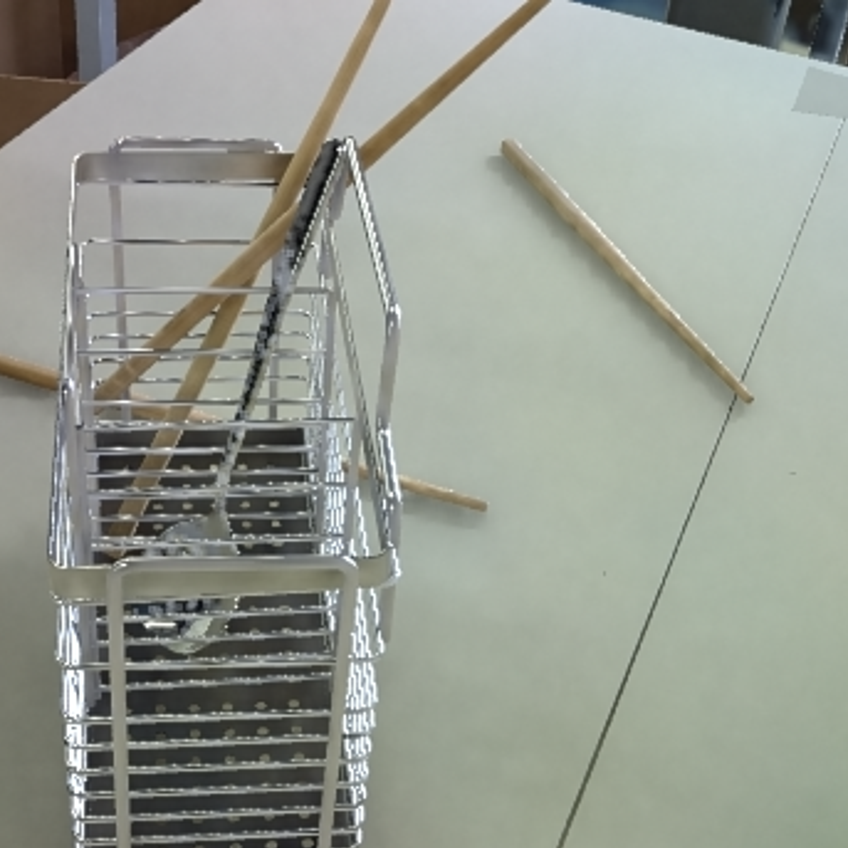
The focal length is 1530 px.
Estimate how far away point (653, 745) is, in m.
0.52
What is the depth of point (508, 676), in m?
0.54
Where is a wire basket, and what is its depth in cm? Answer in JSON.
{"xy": [213, 760], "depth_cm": 47.0}
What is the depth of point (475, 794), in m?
0.50
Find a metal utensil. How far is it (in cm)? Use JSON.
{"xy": [325, 174], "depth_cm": 44.7}
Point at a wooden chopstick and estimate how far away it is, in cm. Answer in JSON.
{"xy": [658, 307], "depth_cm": 72.4}
